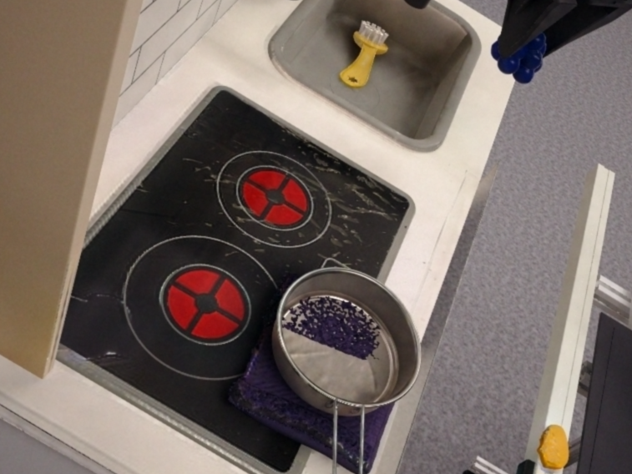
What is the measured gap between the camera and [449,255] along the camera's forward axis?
0.613 m

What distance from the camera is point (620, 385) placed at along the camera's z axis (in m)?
0.592

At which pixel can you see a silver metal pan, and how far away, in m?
(348, 396), 0.478 m

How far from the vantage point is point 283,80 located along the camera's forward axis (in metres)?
0.659

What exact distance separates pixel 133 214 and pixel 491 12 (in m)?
1.883

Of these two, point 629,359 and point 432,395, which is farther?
point 432,395

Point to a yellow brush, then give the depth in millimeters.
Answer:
(366,36), 822 millimeters

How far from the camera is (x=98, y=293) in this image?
0.470 metres

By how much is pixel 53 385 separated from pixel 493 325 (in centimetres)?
116.0

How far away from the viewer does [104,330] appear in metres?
0.458

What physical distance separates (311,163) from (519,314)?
40.34 inches

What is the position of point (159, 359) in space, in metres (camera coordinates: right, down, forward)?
(-0.096, 0.075, 0.460)

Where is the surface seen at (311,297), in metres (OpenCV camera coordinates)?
(-0.003, 0.041, 0.511)

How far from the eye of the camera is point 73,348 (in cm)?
44.4

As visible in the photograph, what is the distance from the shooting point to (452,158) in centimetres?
68.6

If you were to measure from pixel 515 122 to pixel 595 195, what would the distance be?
3.997 feet

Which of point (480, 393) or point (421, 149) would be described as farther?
point (480, 393)

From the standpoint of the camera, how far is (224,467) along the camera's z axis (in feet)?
1.448

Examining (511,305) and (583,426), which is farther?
(511,305)
